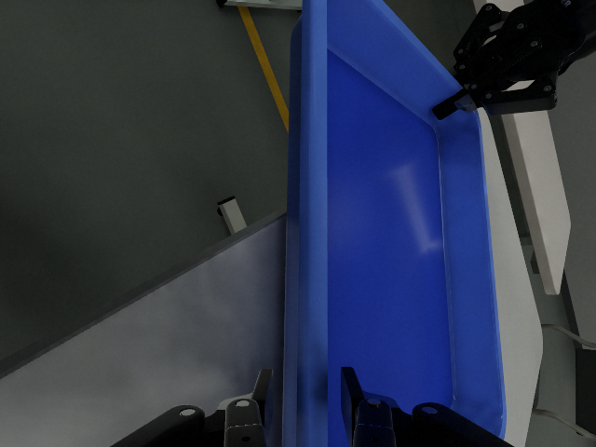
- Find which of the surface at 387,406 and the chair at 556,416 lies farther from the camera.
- The chair at 556,416
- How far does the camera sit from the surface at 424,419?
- 113 millimeters
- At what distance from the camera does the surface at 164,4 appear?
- 1026 millimeters
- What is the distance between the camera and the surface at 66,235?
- 782 millimeters
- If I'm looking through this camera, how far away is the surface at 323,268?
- 174 millimeters
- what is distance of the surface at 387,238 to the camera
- 302 millimeters
